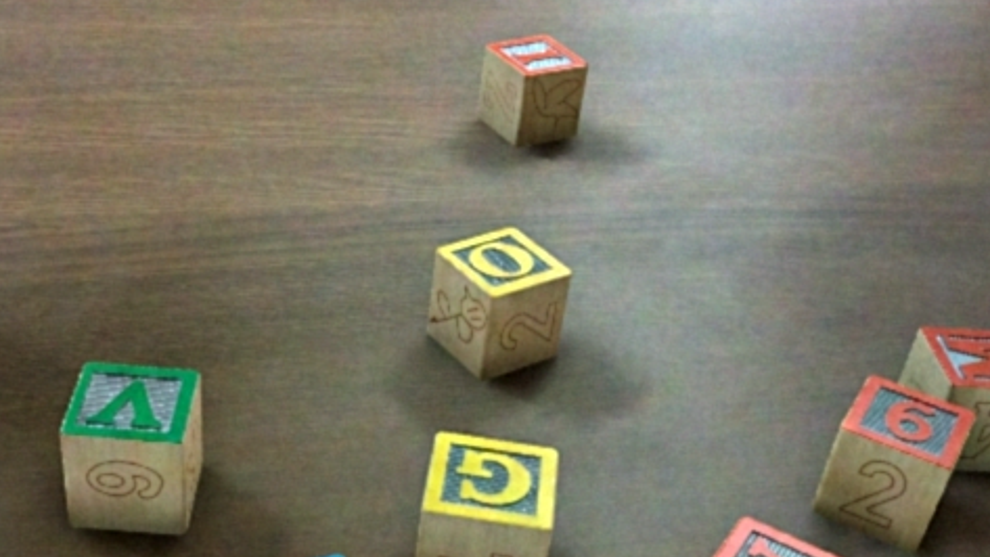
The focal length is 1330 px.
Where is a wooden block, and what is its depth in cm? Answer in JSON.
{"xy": [471, 547], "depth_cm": 30.8}
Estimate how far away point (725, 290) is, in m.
0.45
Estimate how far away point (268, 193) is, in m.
0.47
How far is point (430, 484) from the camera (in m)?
0.31
